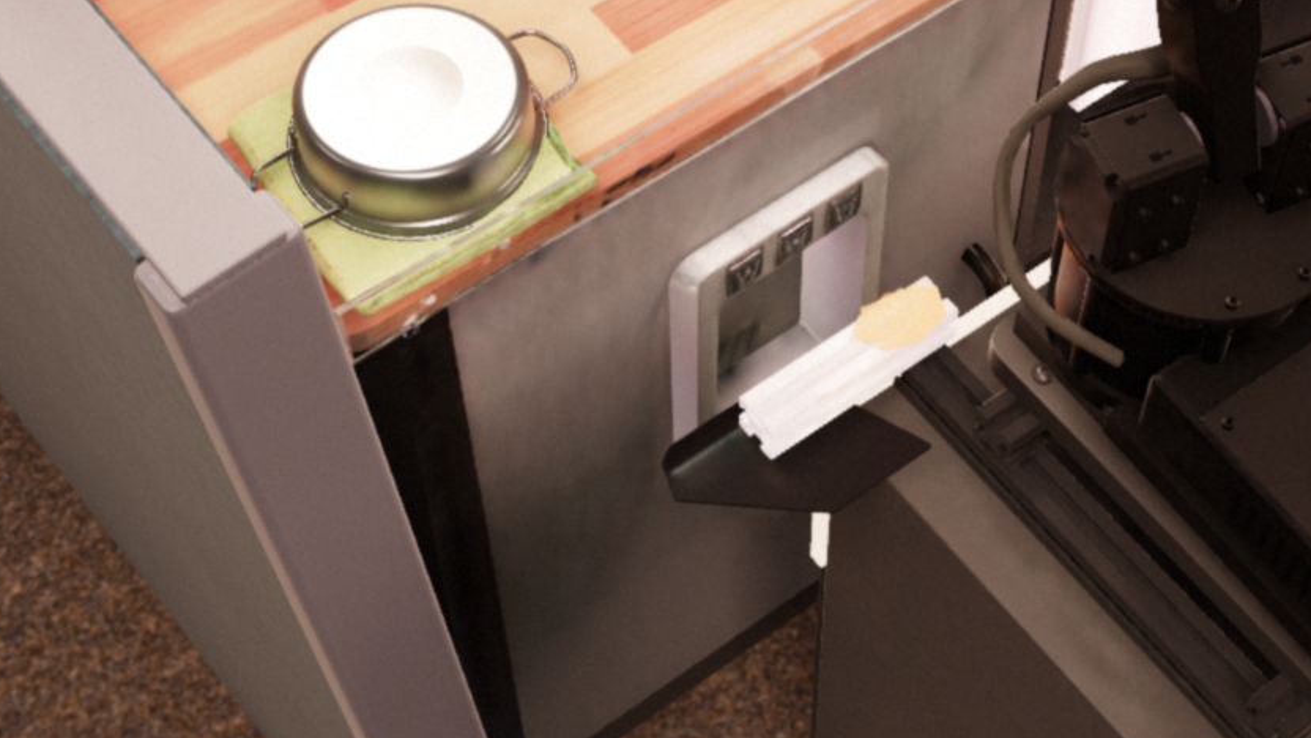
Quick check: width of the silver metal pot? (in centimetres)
9.2 cm
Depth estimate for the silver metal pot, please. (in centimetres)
89.4 cm
